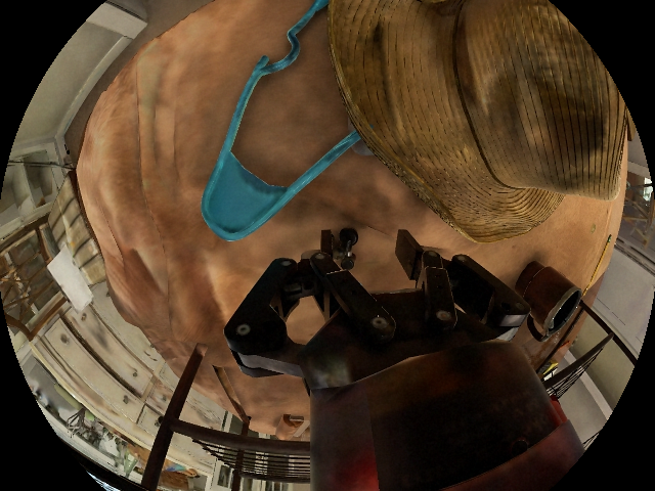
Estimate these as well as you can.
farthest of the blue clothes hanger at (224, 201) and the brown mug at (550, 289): brown mug
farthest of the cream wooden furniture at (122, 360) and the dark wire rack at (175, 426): cream wooden furniture
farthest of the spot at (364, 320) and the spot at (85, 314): spot at (85, 314)
